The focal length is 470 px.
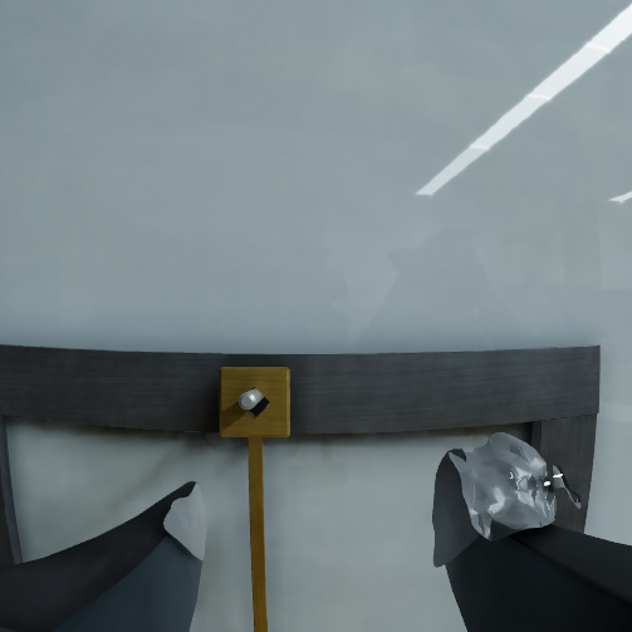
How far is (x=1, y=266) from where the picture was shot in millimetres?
178

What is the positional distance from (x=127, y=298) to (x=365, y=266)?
0.319 feet

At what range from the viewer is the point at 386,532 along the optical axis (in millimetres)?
183

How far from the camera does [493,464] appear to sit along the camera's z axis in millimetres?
74

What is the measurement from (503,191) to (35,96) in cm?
22.3

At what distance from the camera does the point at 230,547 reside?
0.18 metres

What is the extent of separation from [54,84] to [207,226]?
0.11 meters

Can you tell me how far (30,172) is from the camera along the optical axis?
0.590ft

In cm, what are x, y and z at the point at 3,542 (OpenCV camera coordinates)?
(-14.1, 10.6, 16.5)

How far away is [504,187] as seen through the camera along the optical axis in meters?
0.19

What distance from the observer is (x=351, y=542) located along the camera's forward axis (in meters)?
0.18

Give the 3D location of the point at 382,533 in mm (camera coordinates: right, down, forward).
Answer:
(28, 92, 183)

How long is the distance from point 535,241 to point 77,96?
219mm

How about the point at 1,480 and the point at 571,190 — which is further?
the point at 571,190

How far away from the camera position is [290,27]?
187 millimetres

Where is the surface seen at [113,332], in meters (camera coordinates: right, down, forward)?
(-0.083, 0.007, 0.180)

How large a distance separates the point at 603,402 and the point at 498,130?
0.442 ft

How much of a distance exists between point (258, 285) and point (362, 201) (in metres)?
0.05

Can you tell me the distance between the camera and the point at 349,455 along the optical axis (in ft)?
0.60
